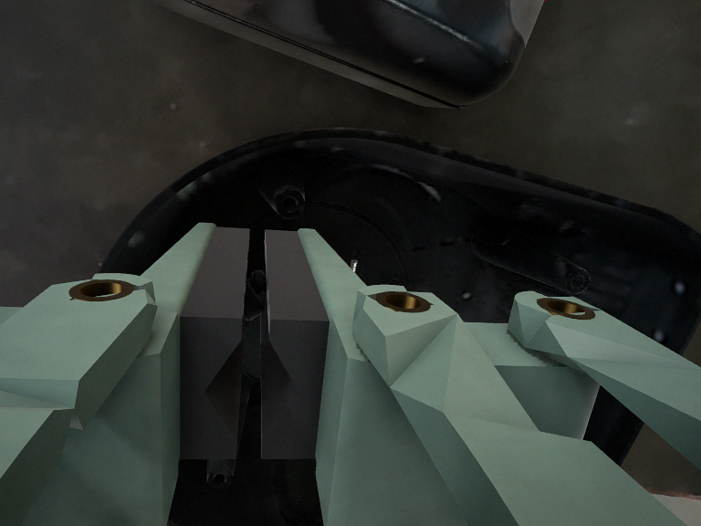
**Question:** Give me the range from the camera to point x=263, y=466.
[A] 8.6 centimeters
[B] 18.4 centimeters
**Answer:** [B]

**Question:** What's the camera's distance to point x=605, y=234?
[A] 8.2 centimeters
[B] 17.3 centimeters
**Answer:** [B]

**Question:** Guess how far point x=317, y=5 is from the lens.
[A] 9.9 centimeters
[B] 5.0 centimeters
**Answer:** [A]

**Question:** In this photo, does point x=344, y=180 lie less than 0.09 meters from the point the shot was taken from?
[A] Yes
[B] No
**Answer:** [B]

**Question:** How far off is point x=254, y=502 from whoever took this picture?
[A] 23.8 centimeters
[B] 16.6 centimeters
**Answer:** [B]

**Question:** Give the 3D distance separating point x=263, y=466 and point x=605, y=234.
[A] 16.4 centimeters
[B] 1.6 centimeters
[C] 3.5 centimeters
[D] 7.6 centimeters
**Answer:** [A]

